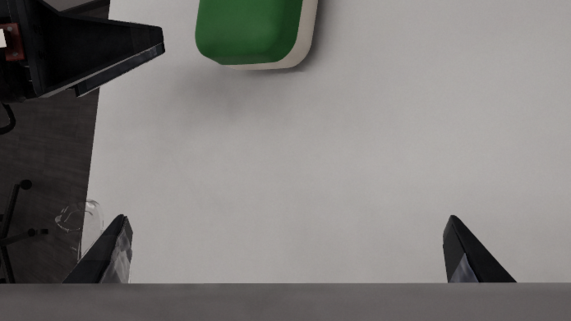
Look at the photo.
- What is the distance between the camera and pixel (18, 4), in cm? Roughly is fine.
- Depth: 26cm.
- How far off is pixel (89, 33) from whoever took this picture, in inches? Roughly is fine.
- 12in.
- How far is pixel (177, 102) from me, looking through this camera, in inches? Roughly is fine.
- Around 19in.
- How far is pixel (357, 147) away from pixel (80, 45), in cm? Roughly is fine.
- They're about 19cm apart.
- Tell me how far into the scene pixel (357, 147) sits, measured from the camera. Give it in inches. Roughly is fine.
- About 13in.
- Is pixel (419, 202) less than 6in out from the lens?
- no
